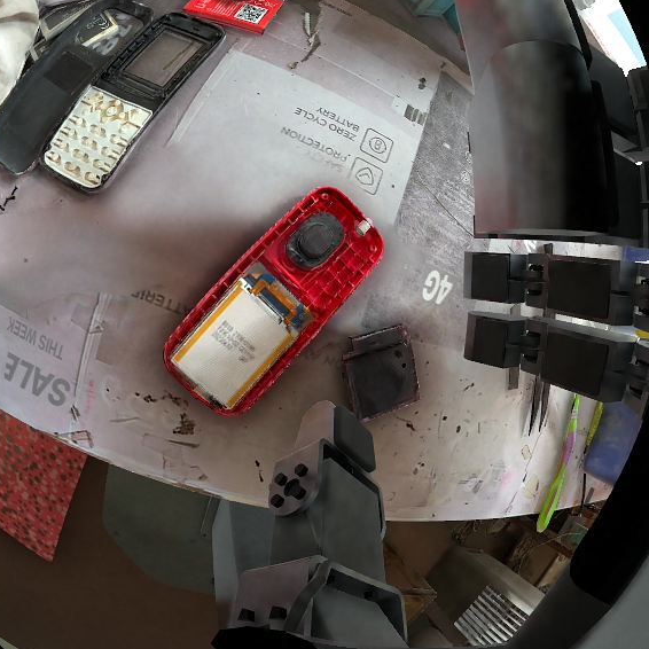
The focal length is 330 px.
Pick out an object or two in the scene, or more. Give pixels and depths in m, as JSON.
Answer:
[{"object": "open red mobile phone", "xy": [234, 328], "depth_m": 0.134}, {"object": "red battery", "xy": [256, 8], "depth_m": 0.124}, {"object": "black rectangular slab", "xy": [370, 383], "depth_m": 0.160}, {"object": "black phone back shell", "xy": [41, 94], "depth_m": 0.096}, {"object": "white keypad", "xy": [86, 135], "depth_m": 0.110}]

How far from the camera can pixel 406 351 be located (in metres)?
0.17

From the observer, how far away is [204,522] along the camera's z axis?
501 mm

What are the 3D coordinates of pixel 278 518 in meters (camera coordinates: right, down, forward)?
(-0.014, 0.057, 0.084)

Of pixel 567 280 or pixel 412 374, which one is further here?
pixel 412 374

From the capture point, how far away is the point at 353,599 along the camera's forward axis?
65 mm

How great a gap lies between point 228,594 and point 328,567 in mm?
381

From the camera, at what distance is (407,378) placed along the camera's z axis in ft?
0.55

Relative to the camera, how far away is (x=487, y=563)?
108.9 cm

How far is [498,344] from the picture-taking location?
0.13m

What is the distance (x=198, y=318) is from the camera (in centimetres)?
13.6

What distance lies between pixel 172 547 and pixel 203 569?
8.4cm

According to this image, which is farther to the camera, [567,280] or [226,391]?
[226,391]

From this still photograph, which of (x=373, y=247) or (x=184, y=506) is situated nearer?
(x=373, y=247)

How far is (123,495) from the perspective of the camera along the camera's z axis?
1.524 feet

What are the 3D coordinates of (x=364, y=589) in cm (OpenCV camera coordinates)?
(1.0, 7.2, 6.8)

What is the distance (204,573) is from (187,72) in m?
0.78

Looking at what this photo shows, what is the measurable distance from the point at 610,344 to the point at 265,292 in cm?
14.2
